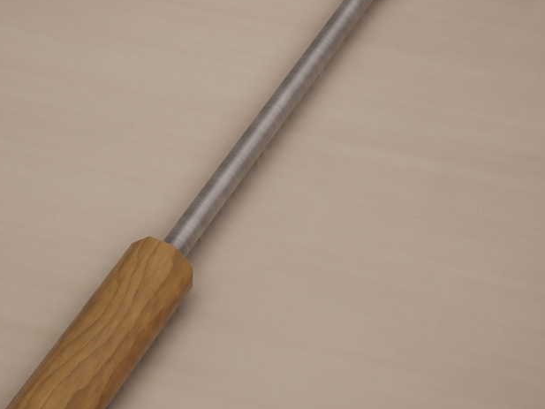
Question: Depth of pixel x=254, y=302 from the viewer? [millimeters] Just the number.
Answer: 509

Question: What distance separates pixel x=202, y=298 from the camera? [millimeters] Just the number.
Answer: 509

Question: What depth does the camera see the rod at pixel x=134, y=308 at? [millimeters] Just the number.
Answer: 480

Question: What's the camera's distance to pixel x=284, y=278? [millimeters] Just the number.
Answer: 515

Question: Tell me how far into the scene pixel x=442, y=284 sits, measured from the camera. [millimeters] Just the number.
Answer: 515

Question: How far from the camera would you say pixel x=162, y=136 is? [millimeters] Just the number.
Answer: 555

Question: Work out how far pixel x=41, y=405 is from the camera's viewpoint. [millimeters] Just the number.
Answer: 454

